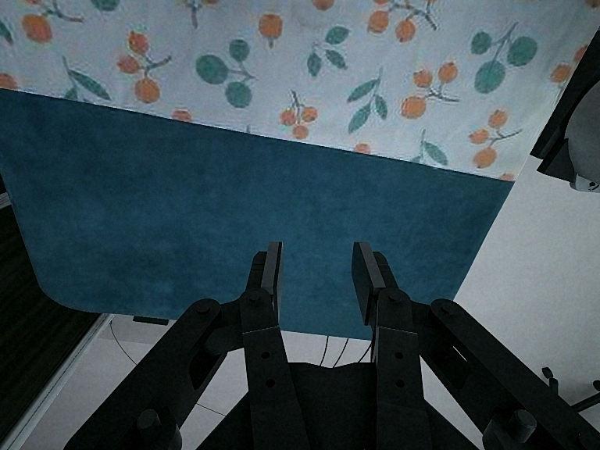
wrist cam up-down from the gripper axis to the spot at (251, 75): 2.6 in up.
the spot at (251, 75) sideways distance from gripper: 2.6 in to the left.
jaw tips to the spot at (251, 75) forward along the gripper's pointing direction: 10.7 in.
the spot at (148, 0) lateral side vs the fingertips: Left.
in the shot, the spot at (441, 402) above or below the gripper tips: Below.
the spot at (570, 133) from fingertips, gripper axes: 12.7 in to the right, 0.1 in up and 10.1 in forward.
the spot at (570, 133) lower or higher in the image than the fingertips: Higher.
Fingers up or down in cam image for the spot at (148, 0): Up.
